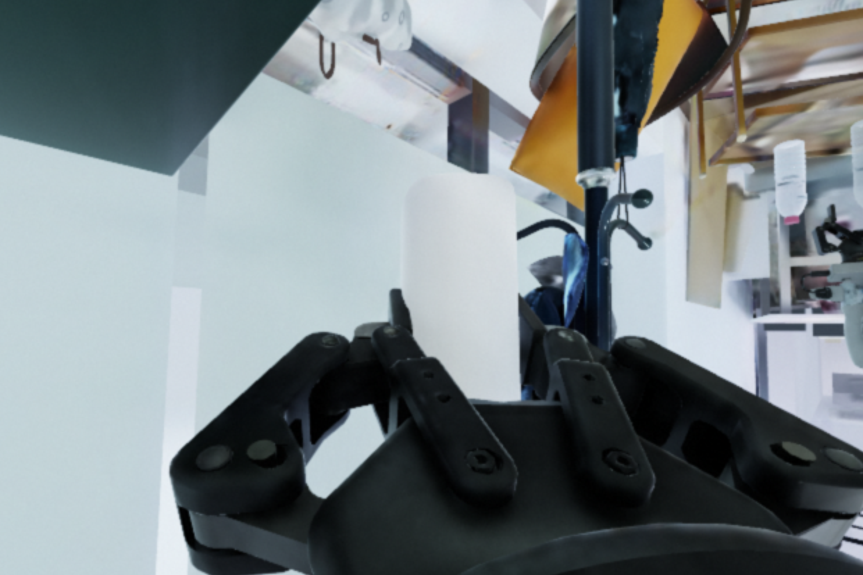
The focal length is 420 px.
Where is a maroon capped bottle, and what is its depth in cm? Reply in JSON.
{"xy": [796, 199], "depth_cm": 112.5}
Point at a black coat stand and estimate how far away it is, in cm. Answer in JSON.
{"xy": [596, 102], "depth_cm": 58.5}
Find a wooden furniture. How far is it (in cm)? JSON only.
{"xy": [776, 60], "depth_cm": 113.8}
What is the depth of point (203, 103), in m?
0.287
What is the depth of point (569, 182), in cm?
105.7
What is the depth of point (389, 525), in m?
0.067
